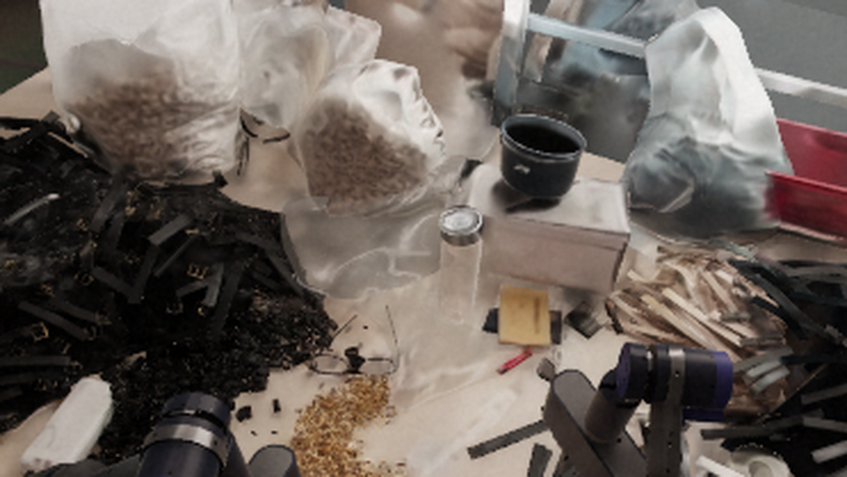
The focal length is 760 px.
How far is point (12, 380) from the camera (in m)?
1.073
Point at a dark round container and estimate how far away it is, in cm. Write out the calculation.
Position in the image: (526, 165)
Endpoints: (502, 145), (577, 170)
Size in the image = √((577 - 502)² + (170 - 145)²) = 79 px
True size ≈ 14.0 cm
Depth = focal length × true size / size in the image = 760 × 14.0 / 79 = 134.7 cm
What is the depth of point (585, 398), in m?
0.881
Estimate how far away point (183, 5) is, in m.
1.231
